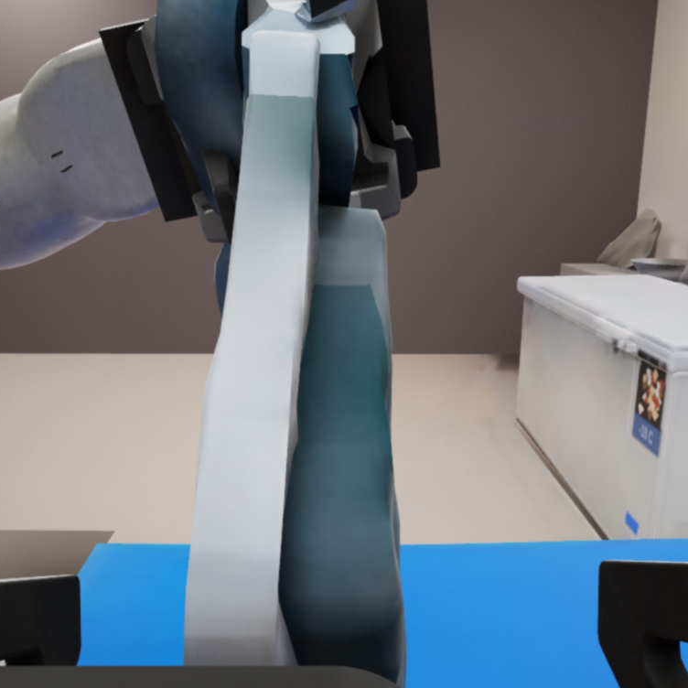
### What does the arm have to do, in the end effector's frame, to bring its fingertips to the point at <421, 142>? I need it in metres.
Right: 0.032 metres, up: 0.110 metres and forward: 0.118 metres

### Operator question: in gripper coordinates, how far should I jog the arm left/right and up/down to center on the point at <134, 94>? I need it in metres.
Left: 0.064 metres and up: 0.121 metres

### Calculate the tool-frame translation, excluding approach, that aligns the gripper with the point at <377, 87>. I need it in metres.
Right: 0.013 metres and up: 0.116 metres

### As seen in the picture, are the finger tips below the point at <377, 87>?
Yes

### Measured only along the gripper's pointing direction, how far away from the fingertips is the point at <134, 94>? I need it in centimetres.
10.4 centimetres

